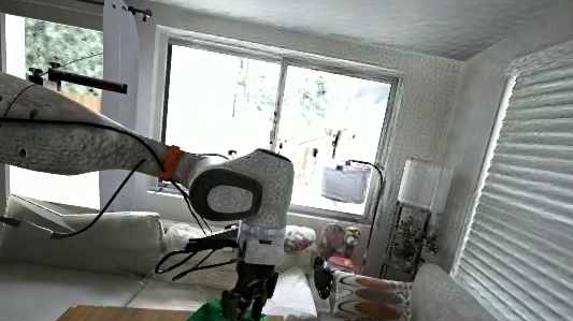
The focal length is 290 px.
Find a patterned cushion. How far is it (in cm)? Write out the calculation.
Pixel: (373, 297)
Opposite edges: (336, 295), (410, 307)
Apparent span = √((410 - 336)² + (307 - 295)²) = 75 px
Physical span ≈ 43.2 cm
Depth = focal length · physical span / apparent span = 290 · 43.2 / 75 = 167.0 cm
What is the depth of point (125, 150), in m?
0.456
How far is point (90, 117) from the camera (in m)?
0.380
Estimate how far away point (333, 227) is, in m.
2.196
